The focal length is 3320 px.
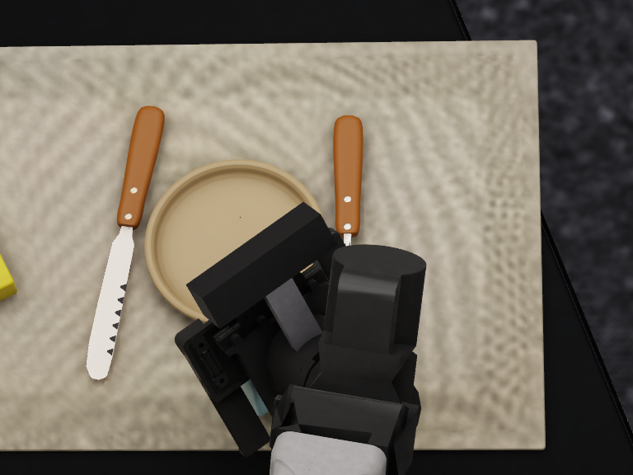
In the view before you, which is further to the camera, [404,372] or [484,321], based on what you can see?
[484,321]

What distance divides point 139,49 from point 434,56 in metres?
0.209

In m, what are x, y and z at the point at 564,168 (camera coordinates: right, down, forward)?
(0.232, -0.065, 3.110)

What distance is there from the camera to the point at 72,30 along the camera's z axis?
2364mm

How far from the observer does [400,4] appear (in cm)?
235.5

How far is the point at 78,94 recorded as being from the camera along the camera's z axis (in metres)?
2.339

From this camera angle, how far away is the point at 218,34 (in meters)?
2.355

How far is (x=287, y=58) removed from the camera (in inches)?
92.11

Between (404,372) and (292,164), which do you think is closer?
(404,372)

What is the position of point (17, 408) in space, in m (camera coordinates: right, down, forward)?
(-0.202, 0.116, 2.244)

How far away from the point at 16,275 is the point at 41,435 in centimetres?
12.0

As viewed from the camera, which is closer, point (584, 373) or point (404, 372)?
point (404, 372)

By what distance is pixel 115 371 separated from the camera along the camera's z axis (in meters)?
2.250

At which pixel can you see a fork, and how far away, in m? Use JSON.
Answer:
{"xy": [345, 138], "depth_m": 2.299}

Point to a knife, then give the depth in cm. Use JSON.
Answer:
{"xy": [131, 204], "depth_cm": 229.0}

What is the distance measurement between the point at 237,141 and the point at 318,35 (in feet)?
0.328

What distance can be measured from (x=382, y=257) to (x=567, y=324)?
278 millimetres

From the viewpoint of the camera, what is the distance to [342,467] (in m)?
1.892

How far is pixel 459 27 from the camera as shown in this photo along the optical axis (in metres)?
2.345
